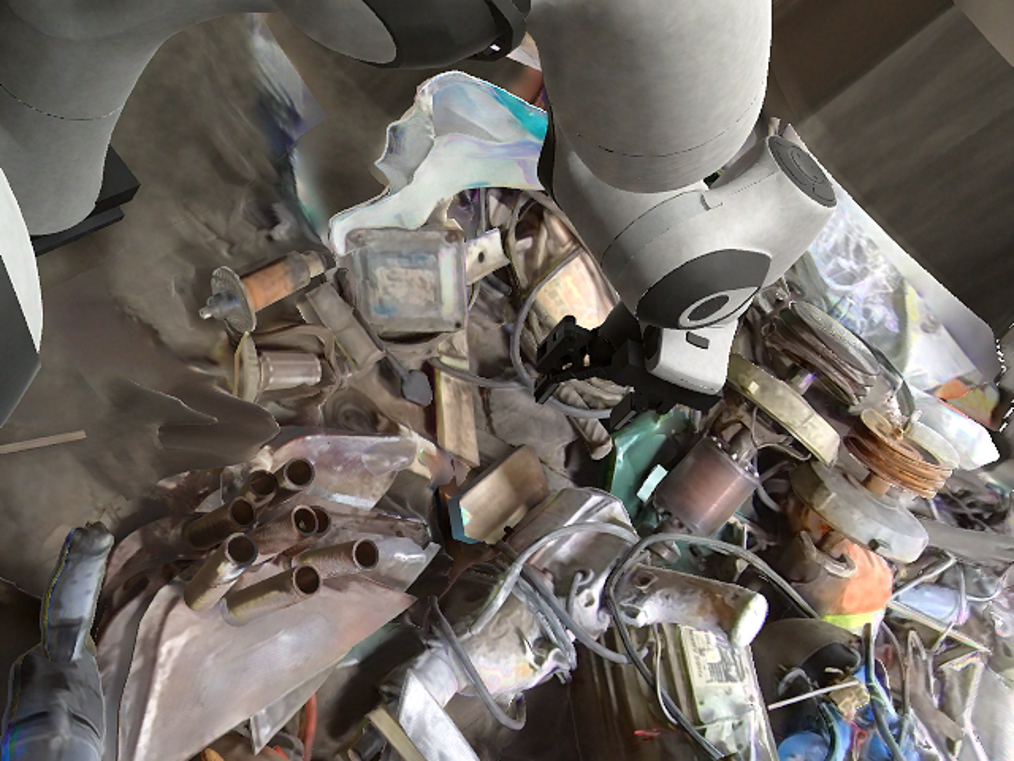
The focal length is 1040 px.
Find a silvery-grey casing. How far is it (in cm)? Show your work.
Location: (556, 598)
Endpoints: (472, 564), (568, 683)
Apparent size = √((568 - 472)² + (683 - 564)²) = 153 px
True size ≈ 13.5 cm
Distance from the camera = focal length · true size / apparent size = 1040 · 13.5 / 153 = 91.8 cm
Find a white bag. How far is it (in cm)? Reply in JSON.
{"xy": [447, 160], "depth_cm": 95.7}
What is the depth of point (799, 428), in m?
1.026
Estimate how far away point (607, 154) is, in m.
0.506
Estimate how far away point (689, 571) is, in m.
1.171
